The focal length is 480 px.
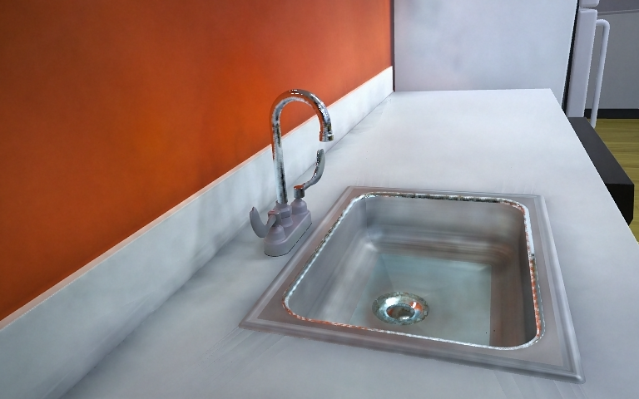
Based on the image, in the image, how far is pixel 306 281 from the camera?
0.681 m

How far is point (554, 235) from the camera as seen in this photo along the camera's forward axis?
2.363 ft

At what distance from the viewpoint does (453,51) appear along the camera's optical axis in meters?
1.975

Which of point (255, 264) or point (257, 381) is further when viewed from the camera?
point (255, 264)

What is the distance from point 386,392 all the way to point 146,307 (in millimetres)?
318

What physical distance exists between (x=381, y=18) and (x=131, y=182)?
1447 mm

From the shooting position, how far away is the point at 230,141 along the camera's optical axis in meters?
0.791

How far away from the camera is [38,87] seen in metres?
0.452

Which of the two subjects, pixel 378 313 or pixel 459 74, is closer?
pixel 378 313

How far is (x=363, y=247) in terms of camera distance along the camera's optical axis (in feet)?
3.054

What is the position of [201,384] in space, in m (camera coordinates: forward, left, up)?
(0.481, 0.119, -0.188)

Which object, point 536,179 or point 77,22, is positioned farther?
point 536,179

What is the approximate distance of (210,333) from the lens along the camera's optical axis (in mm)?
558

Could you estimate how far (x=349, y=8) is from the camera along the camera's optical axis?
1.391 m

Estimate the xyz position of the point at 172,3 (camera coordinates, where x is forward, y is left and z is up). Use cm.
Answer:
(63.1, 19.5, 26.0)

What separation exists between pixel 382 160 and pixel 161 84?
62.3 cm

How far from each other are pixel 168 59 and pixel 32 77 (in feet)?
0.689
